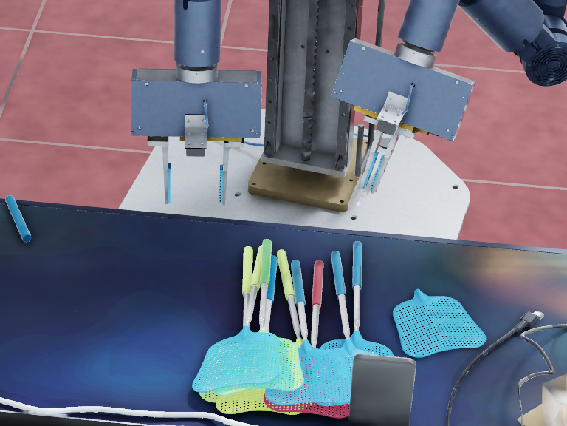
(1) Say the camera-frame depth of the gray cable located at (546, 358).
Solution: 2.10 m
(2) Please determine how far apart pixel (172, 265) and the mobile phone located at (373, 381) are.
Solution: 0.41 m
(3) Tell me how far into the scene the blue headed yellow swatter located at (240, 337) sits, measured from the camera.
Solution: 2.21 m
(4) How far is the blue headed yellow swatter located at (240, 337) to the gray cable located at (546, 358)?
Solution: 0.37 m
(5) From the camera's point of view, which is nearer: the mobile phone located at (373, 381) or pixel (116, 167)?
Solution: the mobile phone located at (373, 381)
